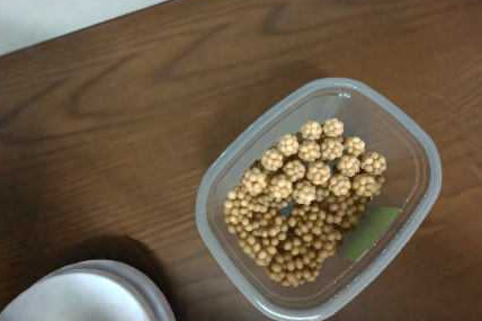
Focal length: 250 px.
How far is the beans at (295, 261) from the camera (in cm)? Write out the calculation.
Physical span ≈ 3.0 cm
Edge pixels: (282, 283), (305, 246)
Span in the image = √((305 - 282)² + (283 - 246)²) = 44 px
Depth = focal length × physical span / span in the image = 250 × 3.0 / 44 = 17.0 cm
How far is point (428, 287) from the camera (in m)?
0.206
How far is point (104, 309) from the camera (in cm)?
18.1
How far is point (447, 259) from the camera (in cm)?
21.1
